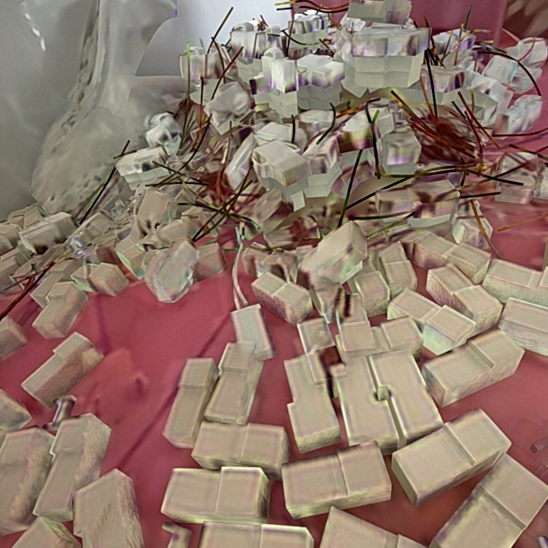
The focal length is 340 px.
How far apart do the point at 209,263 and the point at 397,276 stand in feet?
0.26

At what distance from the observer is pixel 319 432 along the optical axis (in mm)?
89

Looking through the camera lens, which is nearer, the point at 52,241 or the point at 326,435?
the point at 326,435

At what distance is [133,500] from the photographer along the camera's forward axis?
3.67 inches

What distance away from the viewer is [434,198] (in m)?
0.13

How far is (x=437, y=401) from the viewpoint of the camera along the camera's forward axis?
0.10 m

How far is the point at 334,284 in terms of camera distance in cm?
12.3

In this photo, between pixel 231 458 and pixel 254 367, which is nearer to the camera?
pixel 231 458

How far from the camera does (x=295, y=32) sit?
0.777 feet

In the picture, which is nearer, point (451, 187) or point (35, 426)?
point (35, 426)

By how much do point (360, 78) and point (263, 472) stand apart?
16.8 centimetres

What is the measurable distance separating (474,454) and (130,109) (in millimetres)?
250

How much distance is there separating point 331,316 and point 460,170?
82mm

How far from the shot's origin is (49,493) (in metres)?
0.09

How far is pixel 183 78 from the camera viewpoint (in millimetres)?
213

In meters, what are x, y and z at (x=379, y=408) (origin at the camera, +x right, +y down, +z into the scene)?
(0.028, 0.035, 0.090)

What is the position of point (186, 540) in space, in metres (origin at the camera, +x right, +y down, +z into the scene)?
(-0.021, 0.065, 0.084)
